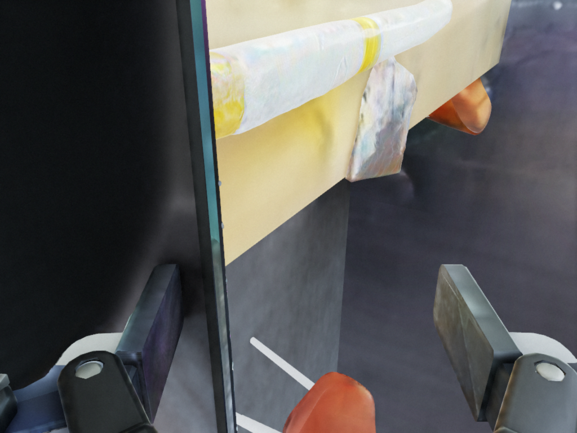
Operator: distance the chair at (325, 389) and the surface at (99, 103)
Report lengths in m.
Robot: 2.037 metres
Operator: How far away does the long roll at (265, 85) sit from the point where this was shot? Report lengths in m.
Robot: 0.386 metres
Operator: Give me the range from the camera to the chair at (325, 389). Report lengths in m.
Robot: 1.982 metres
Operator: The surface at (108, 376) — depth? Report lengths in m.
Robot: 0.085 metres
Operator: How much more remote from the camera is the surface at (183, 56) than the surface at (506, 415)? Report lengths in m.
Robot: 0.022 metres
Operator: Estimate depth: the surface at (115, 418). Report lengths in m.
Robot: 0.076 metres
Operator: i need the depth for the surface at (515, 352)
Report lengths in m.
Robot: 0.094 metres
Operator: How far away from the viewer does the surface at (0, 15) sit? Report lengths in m.
Robot: 0.120 metres
